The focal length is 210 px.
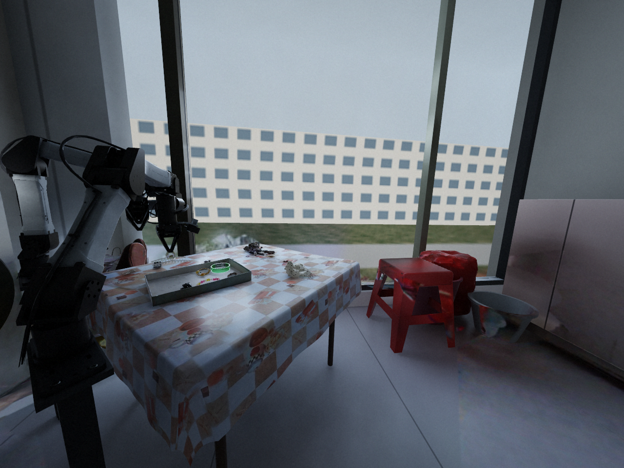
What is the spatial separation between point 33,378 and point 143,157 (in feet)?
1.56

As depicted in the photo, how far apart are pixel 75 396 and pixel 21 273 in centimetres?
65.4

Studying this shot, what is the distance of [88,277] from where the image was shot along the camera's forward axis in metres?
0.38

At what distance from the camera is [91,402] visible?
391 millimetres

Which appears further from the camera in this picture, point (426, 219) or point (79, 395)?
point (426, 219)

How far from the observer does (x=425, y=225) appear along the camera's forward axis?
1691 millimetres

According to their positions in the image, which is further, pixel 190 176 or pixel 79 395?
pixel 190 176

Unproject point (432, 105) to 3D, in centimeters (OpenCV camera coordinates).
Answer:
(92.4, -98.8, 157.4)

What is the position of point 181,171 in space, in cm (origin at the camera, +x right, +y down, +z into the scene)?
(-86.0, -41.3, 135.4)

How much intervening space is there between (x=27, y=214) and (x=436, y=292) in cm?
196.7

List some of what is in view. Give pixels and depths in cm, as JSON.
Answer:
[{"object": "white dotted scrunchie", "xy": [290, 268], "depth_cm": 81.2}]

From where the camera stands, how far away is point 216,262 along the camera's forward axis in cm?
87.2

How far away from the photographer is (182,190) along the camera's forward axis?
1373 millimetres

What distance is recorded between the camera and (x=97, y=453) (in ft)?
1.33

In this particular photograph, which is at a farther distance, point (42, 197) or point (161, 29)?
point (161, 29)

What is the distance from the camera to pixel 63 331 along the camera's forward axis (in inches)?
13.57

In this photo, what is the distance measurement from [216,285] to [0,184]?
134.6cm

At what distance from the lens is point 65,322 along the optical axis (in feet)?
1.15
